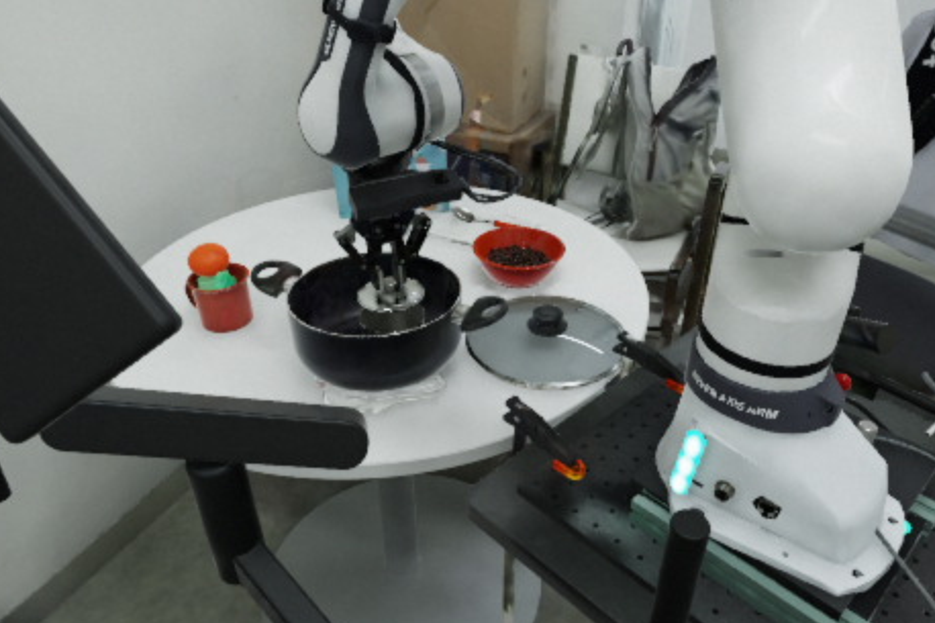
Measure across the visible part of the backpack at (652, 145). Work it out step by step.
Physical size: about 40.4 cm
Endpoints: (617, 222), (688, 67)
Size in pixels = sqrt((688 - 617)^2 + (222 - 67)^2) = 170 px
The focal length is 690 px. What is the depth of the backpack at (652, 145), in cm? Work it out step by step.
Depth = focal length * physical size / size in pixels = 690 * 40.4 / 170 = 164.0 cm
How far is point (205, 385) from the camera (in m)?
0.967
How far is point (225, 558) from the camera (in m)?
0.426
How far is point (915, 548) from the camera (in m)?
0.643
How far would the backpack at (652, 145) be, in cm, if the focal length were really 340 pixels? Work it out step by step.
Depth = focal length * physical size / size in pixels = 340 * 40.4 / 170 = 80.8 cm
